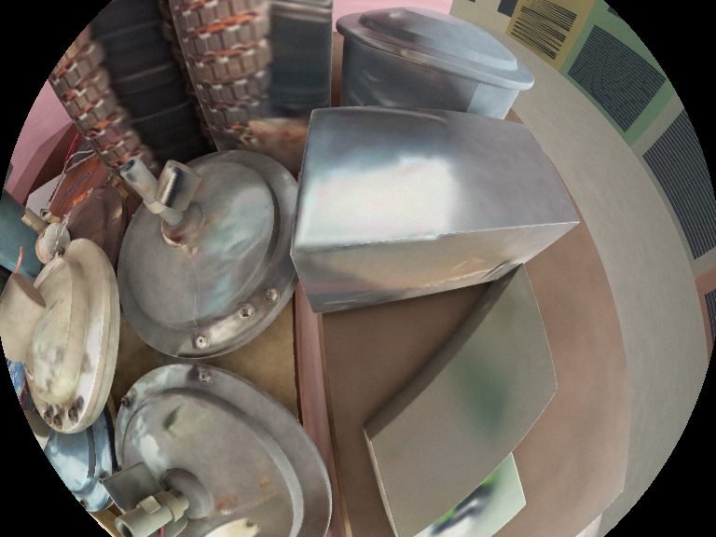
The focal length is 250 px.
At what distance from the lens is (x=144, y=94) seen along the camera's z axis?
0.413ft

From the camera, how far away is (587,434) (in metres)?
0.170

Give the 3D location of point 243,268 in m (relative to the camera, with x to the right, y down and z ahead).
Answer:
(-0.078, 0.000, 0.159)

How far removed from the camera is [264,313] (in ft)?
0.523

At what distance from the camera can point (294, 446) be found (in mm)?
129

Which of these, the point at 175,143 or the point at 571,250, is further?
the point at 571,250

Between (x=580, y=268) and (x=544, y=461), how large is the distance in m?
0.262

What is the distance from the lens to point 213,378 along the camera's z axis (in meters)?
0.140

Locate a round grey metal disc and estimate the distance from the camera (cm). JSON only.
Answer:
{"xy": [225, 289], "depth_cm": 15.3}

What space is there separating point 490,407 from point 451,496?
73 millimetres

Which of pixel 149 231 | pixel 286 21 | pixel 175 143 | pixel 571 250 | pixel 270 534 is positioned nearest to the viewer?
pixel 270 534

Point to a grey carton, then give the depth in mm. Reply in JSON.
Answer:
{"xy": [454, 416], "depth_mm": 141}

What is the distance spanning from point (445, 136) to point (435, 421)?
0.190m

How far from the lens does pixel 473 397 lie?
0.481 ft

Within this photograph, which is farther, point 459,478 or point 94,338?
point 459,478

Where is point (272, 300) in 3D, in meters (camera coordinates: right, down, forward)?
(-0.057, 0.021, 0.160)

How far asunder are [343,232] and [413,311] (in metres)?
0.136

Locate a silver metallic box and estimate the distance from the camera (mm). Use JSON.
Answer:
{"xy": [458, 206], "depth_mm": 121}

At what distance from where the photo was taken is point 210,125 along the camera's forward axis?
7.88 inches

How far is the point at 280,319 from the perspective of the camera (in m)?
0.203
